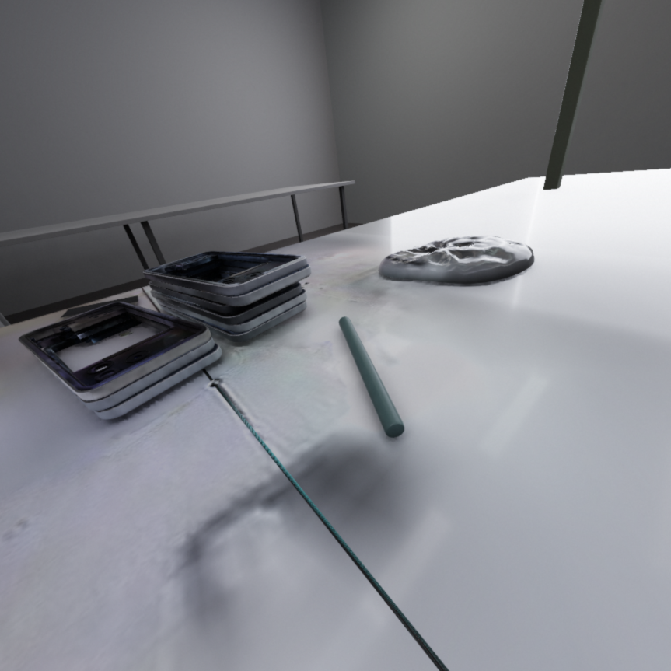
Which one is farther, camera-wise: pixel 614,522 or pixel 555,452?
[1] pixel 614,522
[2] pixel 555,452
2

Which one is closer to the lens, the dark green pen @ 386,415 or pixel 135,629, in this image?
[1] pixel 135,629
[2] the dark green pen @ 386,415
1

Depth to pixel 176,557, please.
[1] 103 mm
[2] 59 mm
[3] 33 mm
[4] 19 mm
1

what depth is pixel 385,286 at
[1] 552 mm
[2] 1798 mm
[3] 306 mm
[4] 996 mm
3

